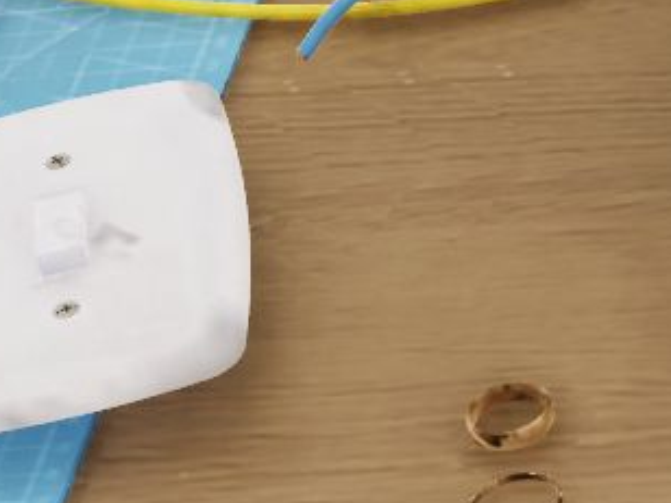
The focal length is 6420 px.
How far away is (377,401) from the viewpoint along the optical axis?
1.456 meters

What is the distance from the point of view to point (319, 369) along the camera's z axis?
1.471m

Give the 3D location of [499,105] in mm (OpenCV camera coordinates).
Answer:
(39, -35, 1542)

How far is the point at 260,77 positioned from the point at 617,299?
0.150 m

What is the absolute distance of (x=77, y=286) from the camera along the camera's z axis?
1.470 m

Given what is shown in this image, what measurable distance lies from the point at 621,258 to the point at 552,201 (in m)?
0.033

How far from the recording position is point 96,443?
146.9 centimetres

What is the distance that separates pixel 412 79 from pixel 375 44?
0.021 metres

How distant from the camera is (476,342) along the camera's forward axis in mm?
1465

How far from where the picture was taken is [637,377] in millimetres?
1439

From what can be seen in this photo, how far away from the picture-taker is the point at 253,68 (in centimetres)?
158.2

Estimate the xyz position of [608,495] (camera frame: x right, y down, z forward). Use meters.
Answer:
(0.060, 0.053, 1.406)

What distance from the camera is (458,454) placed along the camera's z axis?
143.2 centimetres

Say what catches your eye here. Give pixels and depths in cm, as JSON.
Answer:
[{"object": "gold rings", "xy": [510, 440], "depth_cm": 142.5}, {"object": "white switch", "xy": [25, 205], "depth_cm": 150.3}]
